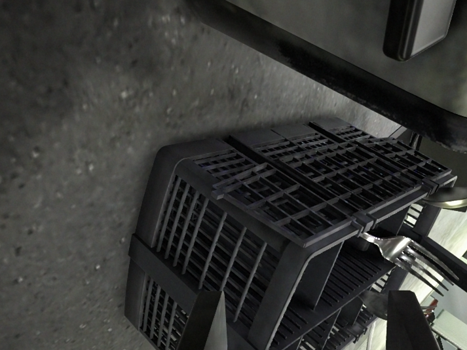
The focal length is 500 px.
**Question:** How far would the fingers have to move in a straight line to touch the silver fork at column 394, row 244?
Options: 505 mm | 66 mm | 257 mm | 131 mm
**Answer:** 257 mm

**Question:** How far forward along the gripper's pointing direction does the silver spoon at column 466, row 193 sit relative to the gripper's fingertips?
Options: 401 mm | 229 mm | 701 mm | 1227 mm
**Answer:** 229 mm

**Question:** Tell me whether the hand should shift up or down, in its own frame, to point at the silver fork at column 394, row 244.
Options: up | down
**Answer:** down

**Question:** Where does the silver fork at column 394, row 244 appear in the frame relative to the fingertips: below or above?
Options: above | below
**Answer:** above

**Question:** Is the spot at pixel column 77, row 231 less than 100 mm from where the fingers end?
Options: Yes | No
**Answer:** No

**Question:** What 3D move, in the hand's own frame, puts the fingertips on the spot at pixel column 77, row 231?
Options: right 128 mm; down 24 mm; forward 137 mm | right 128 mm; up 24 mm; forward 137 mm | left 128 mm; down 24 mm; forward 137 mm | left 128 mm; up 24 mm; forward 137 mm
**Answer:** left 128 mm; down 24 mm; forward 137 mm

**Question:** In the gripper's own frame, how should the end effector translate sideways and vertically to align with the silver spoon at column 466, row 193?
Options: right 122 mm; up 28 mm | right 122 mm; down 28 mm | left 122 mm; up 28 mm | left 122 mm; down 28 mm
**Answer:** right 122 mm; down 28 mm

